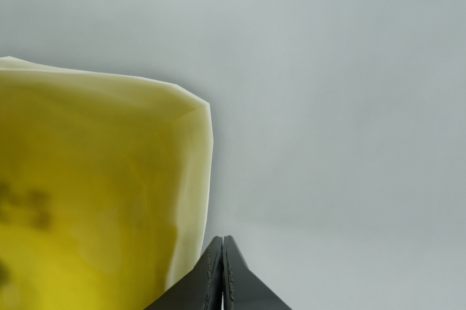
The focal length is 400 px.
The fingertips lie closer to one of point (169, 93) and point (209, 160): point (209, 160).
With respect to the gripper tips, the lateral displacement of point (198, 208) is 8 mm to the left.
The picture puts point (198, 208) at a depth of 141 mm.
